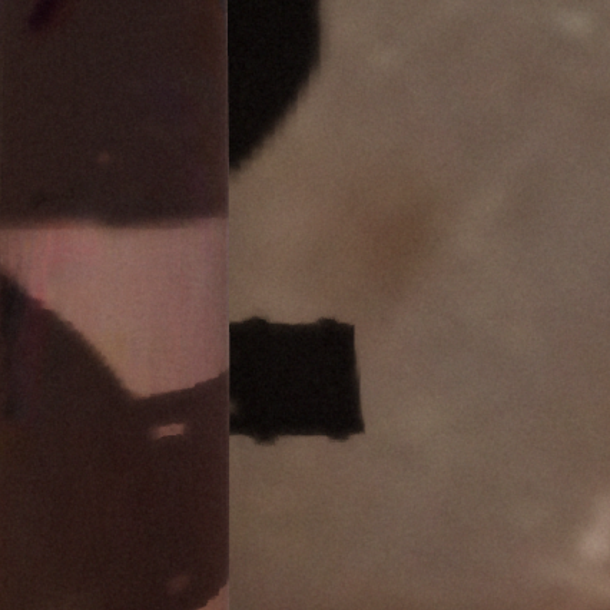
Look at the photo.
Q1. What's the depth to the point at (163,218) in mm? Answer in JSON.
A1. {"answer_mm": 175}

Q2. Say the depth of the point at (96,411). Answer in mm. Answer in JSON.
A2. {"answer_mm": 165}

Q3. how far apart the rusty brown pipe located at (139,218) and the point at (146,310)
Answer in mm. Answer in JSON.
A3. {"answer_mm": 15}

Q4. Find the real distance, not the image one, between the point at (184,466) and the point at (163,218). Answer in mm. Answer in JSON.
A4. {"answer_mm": 41}

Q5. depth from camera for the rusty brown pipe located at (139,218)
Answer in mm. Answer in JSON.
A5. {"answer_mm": 173}

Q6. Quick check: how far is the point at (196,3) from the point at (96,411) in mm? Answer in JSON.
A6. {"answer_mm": 74}

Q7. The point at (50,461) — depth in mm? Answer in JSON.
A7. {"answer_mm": 164}

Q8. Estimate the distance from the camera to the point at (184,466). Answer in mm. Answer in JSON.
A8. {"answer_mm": 169}

